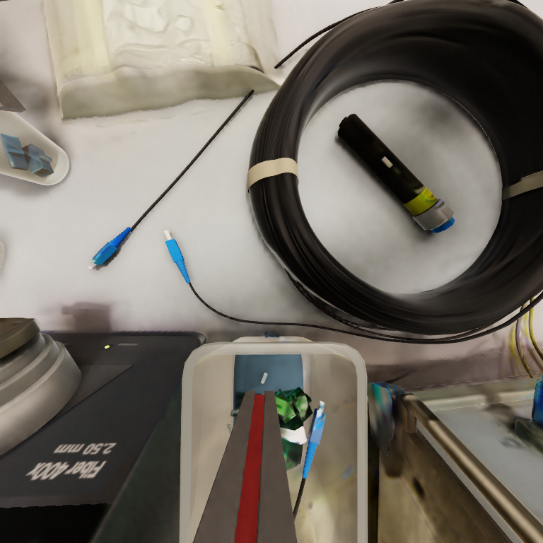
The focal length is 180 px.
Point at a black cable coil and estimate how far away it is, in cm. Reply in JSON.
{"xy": [405, 37], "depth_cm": 16.1}
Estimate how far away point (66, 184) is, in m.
0.185
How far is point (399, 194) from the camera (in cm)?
18.6
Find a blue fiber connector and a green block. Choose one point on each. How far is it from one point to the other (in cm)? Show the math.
Blue fiber connector: at (175, 255), depth ~ 17.8 cm
Green block: at (303, 406), depth ~ 17.1 cm
Offset in the image plane ~ 19.7 cm
Depth offset = 17.8 - 17.1 = 0.7 cm
Total distance = sqrt(offset in the image plane**2 + depth offset**2) = sqrt(19.7**2 + 0.7**2) = 19.7 cm
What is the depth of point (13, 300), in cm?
18.1
